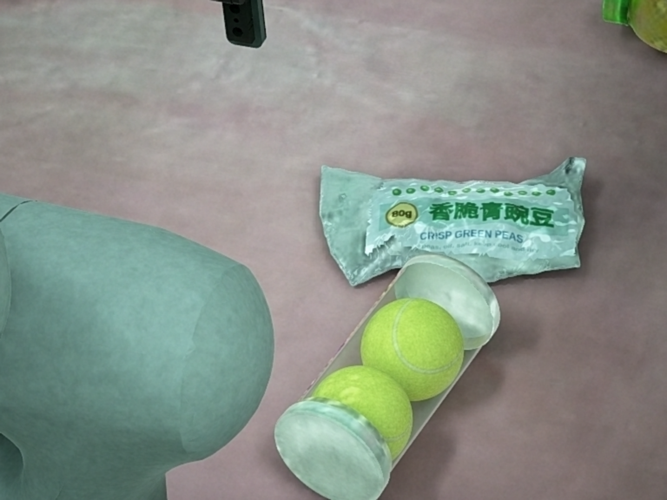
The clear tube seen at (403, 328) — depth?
I'd estimate 4.7 feet.
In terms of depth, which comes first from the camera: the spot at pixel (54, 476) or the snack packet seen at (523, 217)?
The spot at pixel (54, 476), by the look of it.
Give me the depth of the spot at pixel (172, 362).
Approximately 3.3 feet.
